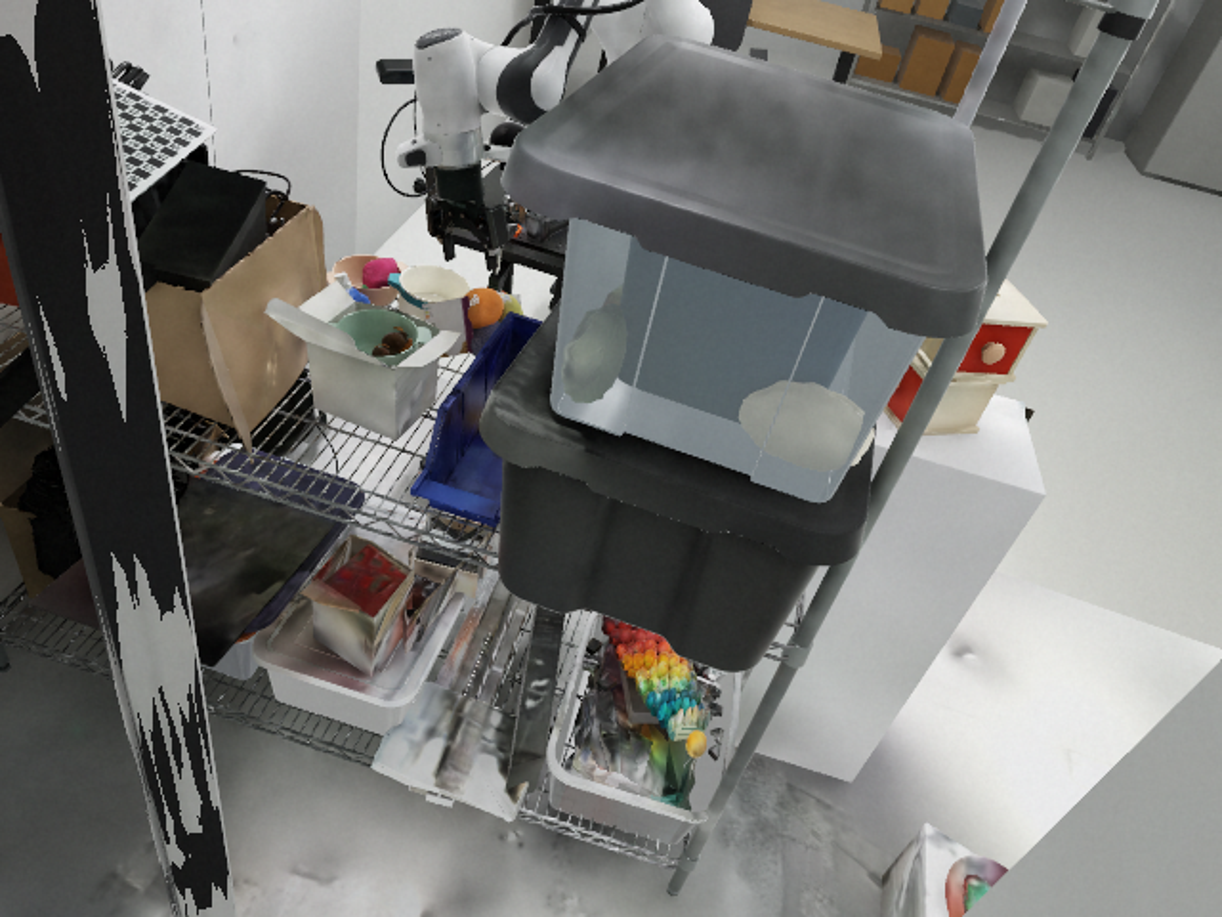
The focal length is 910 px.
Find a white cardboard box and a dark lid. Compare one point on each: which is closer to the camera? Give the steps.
White cardboard box: pixel (338, 386), depth ≈ 131.9 cm
Dark lid: pixel (711, 144), depth ≈ 89.3 cm
Comparison: 89.3 < 131.9
Answer: dark lid
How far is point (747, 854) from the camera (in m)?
1.740
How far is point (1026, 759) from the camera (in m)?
2.041
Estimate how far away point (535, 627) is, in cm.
171.7
